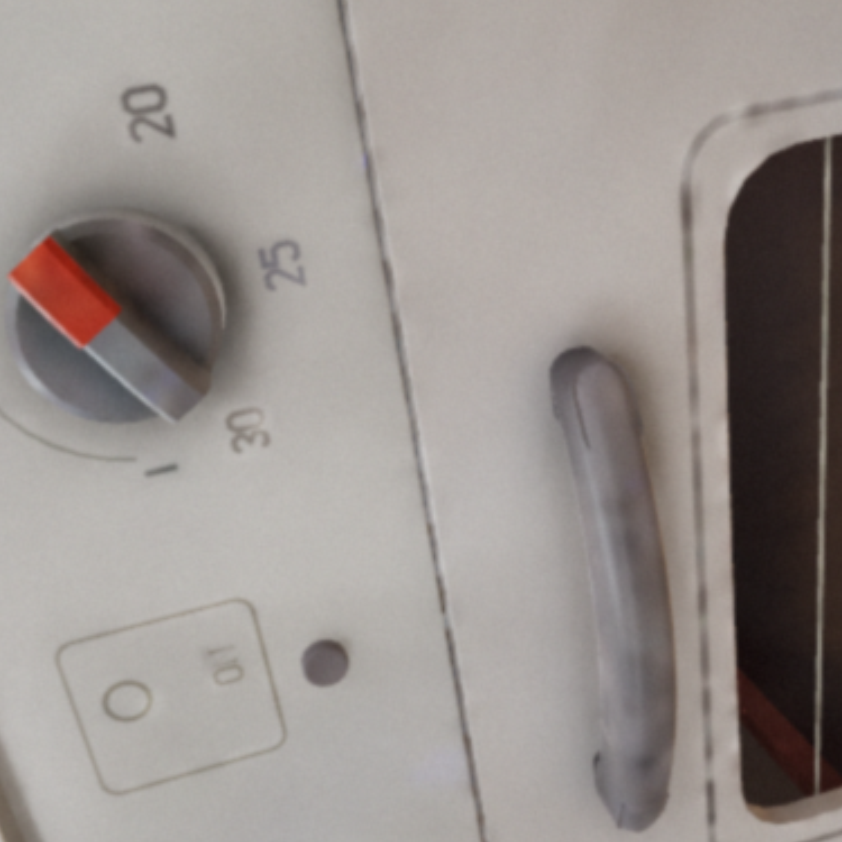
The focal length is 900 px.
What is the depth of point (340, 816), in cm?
22.8
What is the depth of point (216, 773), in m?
0.215
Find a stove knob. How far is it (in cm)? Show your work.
Location: (133, 349)
Opposite edges: (5, 315), (224, 315)
Apparent span = 224 - 5 = 219 px
Actual span ≈ 3.8 cm
Depth = focal length * actual span / apparent span = 900 * 3.8 / 219 = 15.6 cm
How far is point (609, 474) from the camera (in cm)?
18.4
